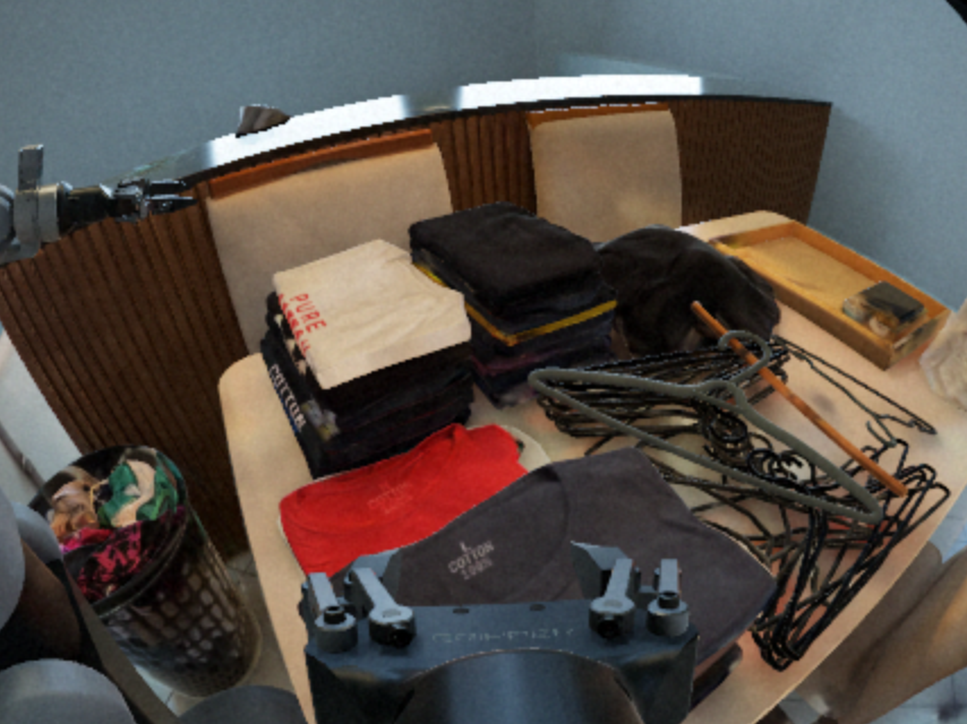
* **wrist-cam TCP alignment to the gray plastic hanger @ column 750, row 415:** Right: 30.3 cm and up: 4.3 cm.
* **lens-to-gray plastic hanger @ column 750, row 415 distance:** 53.8 cm.
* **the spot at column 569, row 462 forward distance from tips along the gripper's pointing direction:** 19.6 cm.
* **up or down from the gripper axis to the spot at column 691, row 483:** Down.
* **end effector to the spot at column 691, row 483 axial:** 29.9 cm.
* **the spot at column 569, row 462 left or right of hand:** Right.
